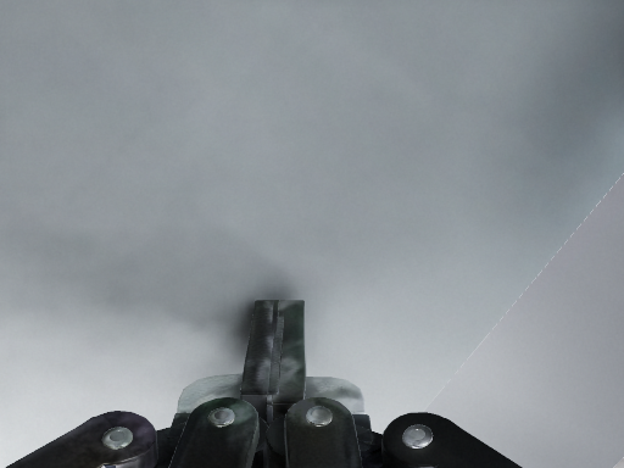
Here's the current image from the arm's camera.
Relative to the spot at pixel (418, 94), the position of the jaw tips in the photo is lower.
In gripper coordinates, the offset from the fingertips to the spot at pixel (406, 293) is 31 mm right, 5 mm up and 12 mm forward.
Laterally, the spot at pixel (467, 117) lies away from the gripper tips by 43 mm right.
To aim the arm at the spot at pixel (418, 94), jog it 31 mm right and 54 mm up.
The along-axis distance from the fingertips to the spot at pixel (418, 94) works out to 13 mm.
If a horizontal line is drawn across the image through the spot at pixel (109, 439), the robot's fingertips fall above it.
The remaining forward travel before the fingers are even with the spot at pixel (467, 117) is 17 mm.
